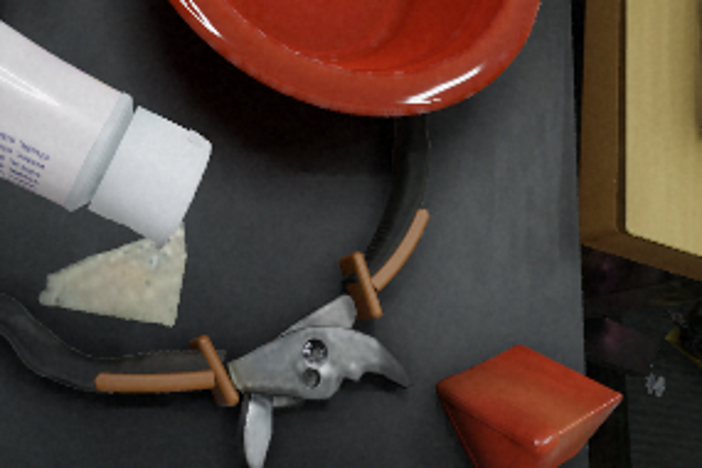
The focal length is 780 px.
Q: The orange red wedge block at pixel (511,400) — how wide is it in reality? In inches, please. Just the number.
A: 2.1
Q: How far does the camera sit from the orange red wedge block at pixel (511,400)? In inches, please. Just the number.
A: 11.1
